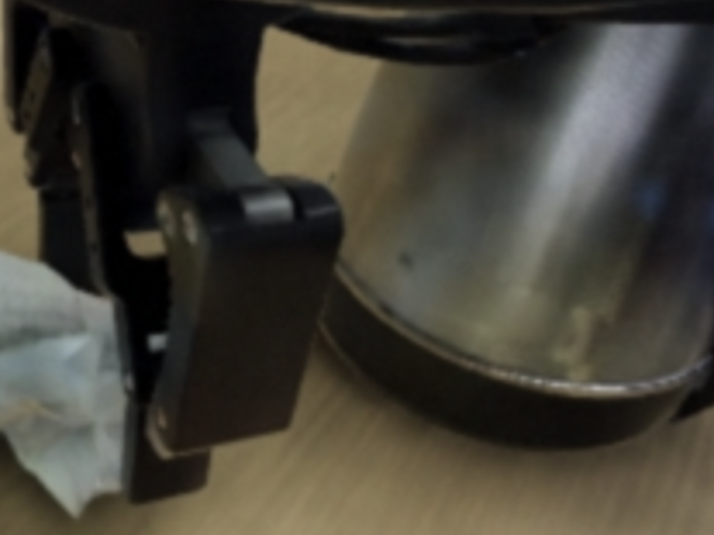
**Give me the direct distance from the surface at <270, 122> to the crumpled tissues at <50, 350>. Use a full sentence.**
The Euclidean distance from the surface at <270, 122> to the crumpled tissues at <50, 350> measures 8.9 inches.

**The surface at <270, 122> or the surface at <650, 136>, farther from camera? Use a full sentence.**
Of the surface at <270, 122> and the surface at <650, 136>, the more distant from the viewpoint is the surface at <270, 122>.

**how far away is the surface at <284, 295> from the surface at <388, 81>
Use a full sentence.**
Measured point to point, the surface at <388, 81> and the surface at <284, 295> are 5.5 inches apart.

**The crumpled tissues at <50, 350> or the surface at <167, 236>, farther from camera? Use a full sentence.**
For the crumpled tissues at <50, 350> versus the surface at <167, 236>, the deeper object is the crumpled tissues at <50, 350>.

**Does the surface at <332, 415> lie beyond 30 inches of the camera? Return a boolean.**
False

